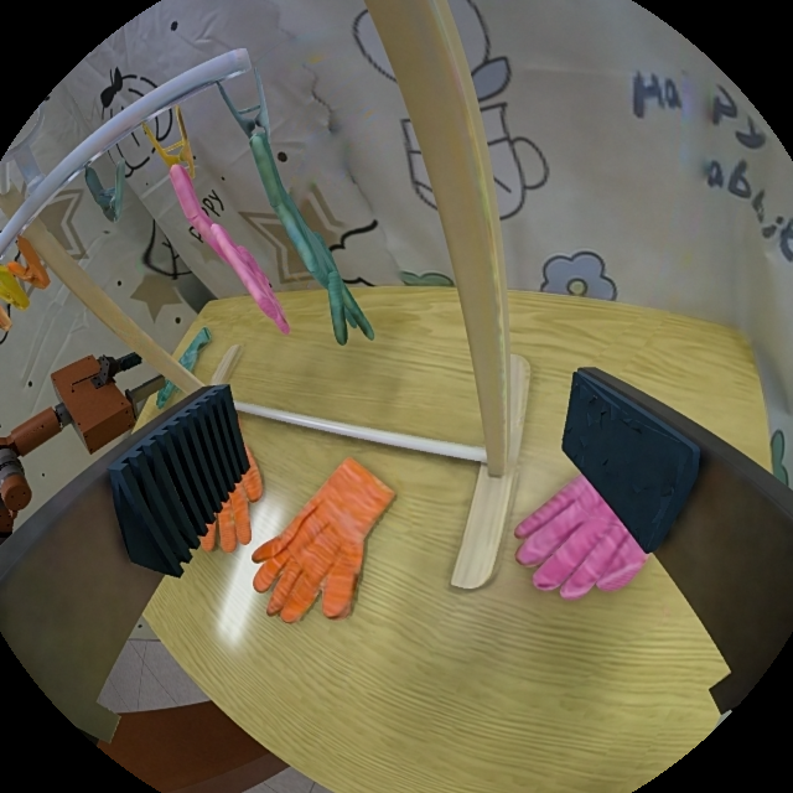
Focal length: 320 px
how far r the fingers from the orange glove seen at column 354, row 506
a) 8.7 in
b) 4.3 in
c) 17.8 in
a
how far r the fingers from the white plastic hanger seen at column 105, row 201
a) 21.8 in
b) 5.6 in
c) 43.2 in
d) 11.0 in
d
how far r the fingers from the pink glove seen at column 217, row 233
a) 10.3 in
b) 7.3 in
b
how far r the fingers from point column 348, row 582
a) 9.1 in
b) 17.8 in
c) 12.7 in
a
how far r the fingers from the teal glove seen at column 290, row 219
a) 14.0 in
b) 6.8 in
b
